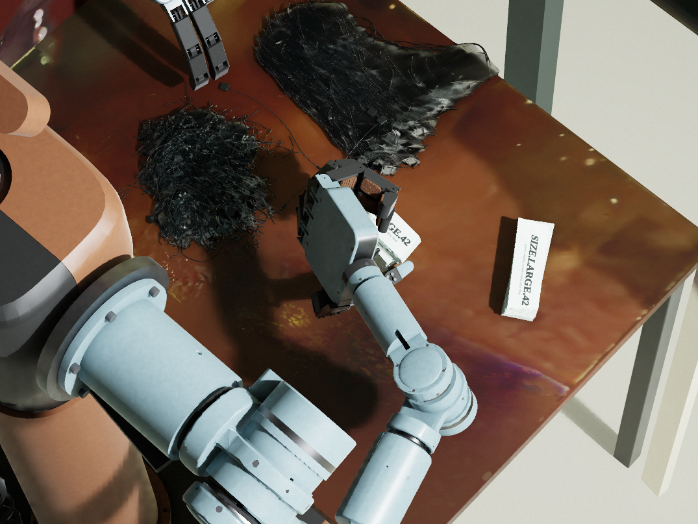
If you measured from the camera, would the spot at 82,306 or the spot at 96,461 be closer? The spot at 82,306.
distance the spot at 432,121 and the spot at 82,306 Around 0.79 m.
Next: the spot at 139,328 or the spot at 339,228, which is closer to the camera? The spot at 139,328.
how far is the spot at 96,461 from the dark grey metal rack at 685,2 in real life Around 0.93 m.
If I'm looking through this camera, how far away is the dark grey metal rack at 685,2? Around 2.85 m.
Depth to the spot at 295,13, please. Around 2.86 m.
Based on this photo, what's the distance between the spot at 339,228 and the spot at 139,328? Around 0.42 m.
